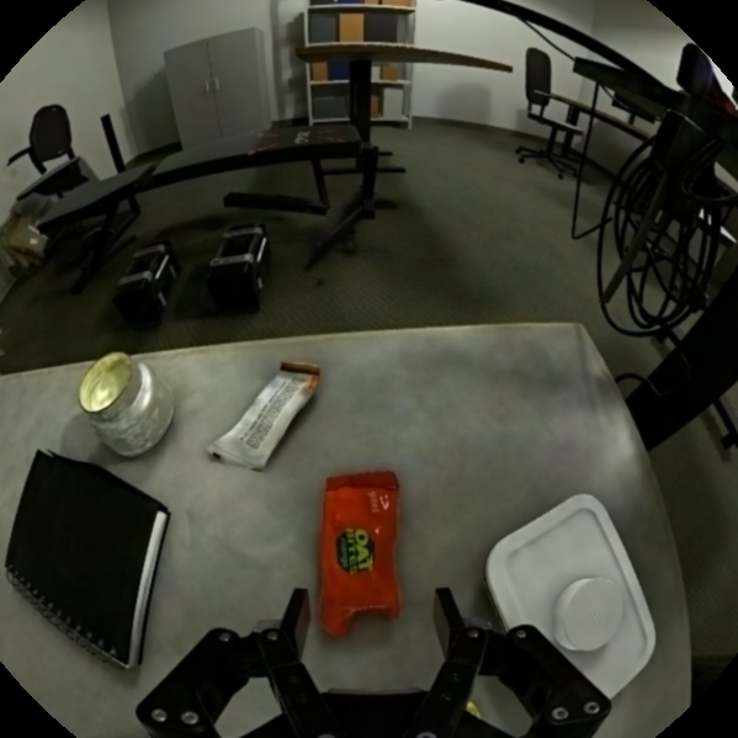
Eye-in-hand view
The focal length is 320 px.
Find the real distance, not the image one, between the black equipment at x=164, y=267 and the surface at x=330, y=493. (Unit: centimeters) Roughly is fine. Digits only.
110
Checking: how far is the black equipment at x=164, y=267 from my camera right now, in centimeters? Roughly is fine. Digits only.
93
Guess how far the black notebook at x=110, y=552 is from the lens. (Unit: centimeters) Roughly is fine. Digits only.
15
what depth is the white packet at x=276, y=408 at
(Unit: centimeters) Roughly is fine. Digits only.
24
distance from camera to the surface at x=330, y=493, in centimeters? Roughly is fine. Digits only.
20
